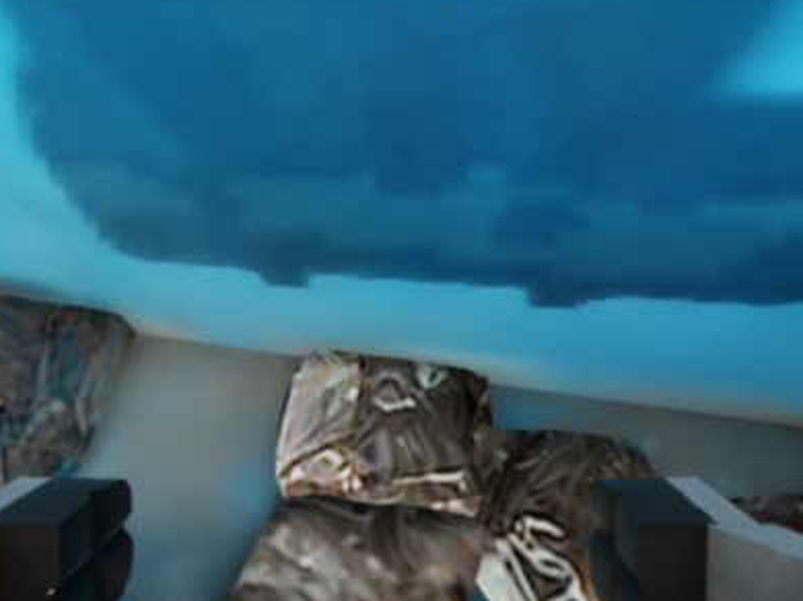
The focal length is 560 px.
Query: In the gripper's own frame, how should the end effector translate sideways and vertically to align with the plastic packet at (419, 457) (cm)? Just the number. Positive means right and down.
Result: [1.1, 3.0]
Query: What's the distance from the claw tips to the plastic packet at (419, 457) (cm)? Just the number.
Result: 11.4
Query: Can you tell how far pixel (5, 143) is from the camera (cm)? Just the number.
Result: 14.7
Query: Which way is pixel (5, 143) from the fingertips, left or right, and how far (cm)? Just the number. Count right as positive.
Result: -9.9
